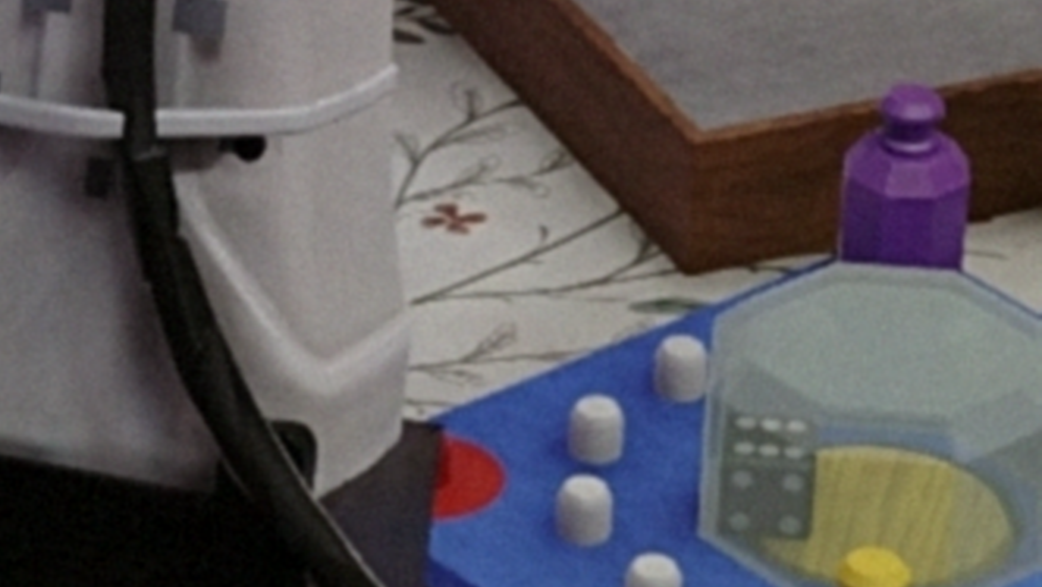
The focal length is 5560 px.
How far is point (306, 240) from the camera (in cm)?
69.7
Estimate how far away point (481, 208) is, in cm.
110.4
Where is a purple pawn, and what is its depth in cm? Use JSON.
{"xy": [902, 189], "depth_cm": 99.4}
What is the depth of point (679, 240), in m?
1.08
